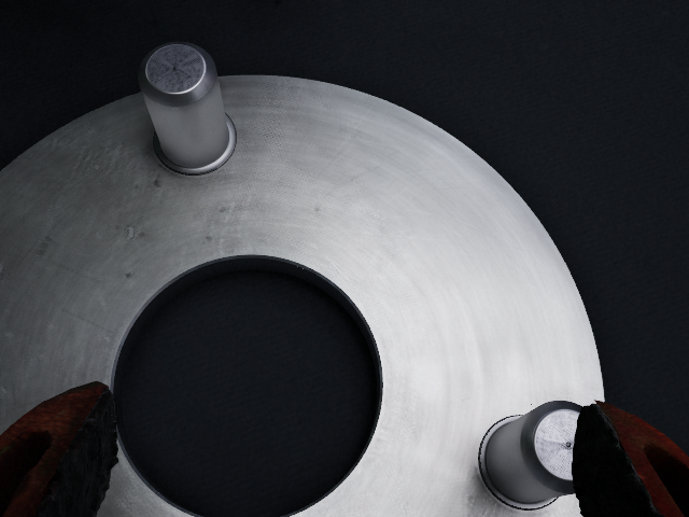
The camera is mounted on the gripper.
Q1. Is the distance from the camera to pixel <582, 222> greater than the distance to pixel <92, 404>? Write 1 for yes and 0 for no.
A1. 1

Q2. Range to pixel <290, 156> in cm?
A2. ~16.0 cm

Q3. Give the depth of pixel <543, 427> relative to the camera. Answer in cm.
A3. ~11.7 cm

Q4. the depth at pixel <621, 15> in cm?
A4. ~18.8 cm

Q5. What depth would a depth sensor at the camera report for pixel <391, 89> in cm?
A5. ~17.7 cm

Q6. What distance separates pixel <510, 208> from the camera in cm?
A6. ~15.8 cm

Q7. What is the true 3D distance from pixel <510, 208> to pixel <290, 156> in cm?
A7. ~4.8 cm

Q8. How far apart are pixel <391, 89> and pixel <92, 404> in real space, point to point in cm?
A8. ~11.2 cm

